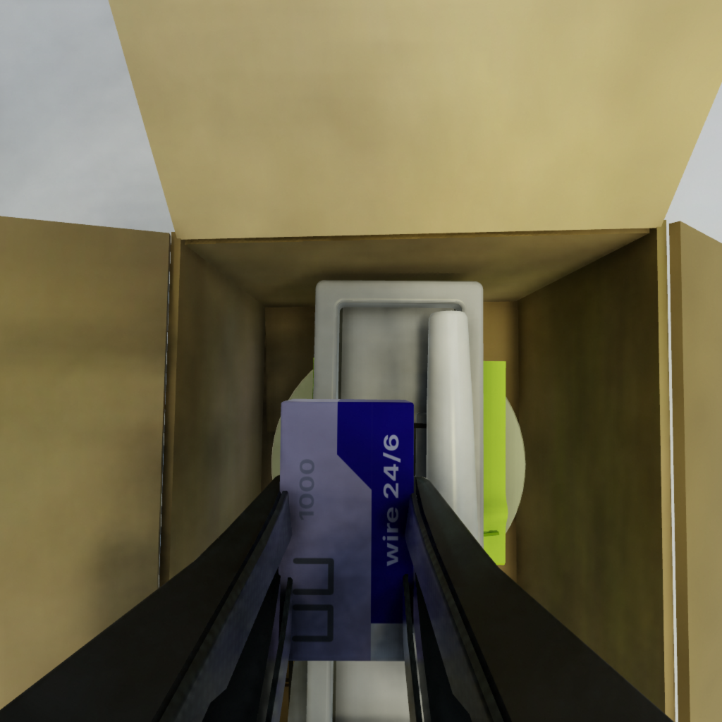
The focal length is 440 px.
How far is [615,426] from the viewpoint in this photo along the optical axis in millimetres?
136

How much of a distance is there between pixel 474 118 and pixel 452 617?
0.101 m

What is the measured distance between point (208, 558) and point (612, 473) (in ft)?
0.412

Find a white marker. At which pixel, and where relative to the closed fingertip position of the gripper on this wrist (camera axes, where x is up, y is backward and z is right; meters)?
[453, 470], offset (-0.001, -0.033, 0.031)

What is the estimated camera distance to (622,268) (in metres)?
0.133

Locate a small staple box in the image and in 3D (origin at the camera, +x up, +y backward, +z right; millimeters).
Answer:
[340, 481], at (-24, -87, -4)

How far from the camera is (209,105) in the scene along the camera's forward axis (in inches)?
3.88

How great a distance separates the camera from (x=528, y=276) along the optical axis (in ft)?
0.558

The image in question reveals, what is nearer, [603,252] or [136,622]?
[136,622]

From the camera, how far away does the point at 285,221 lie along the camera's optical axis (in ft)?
0.378

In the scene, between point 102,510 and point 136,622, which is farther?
point 102,510

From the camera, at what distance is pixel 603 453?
5.59 inches

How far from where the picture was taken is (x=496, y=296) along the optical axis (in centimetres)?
21.0

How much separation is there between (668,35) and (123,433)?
153 millimetres

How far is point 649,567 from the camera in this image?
0.119 meters

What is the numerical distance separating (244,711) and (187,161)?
0.114m

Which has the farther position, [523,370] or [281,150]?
[523,370]

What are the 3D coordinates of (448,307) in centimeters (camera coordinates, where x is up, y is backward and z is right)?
(1.9, -15.6, 3.1)

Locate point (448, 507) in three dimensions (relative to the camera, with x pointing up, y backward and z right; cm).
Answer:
(-2.7, -8.2, 1.6)
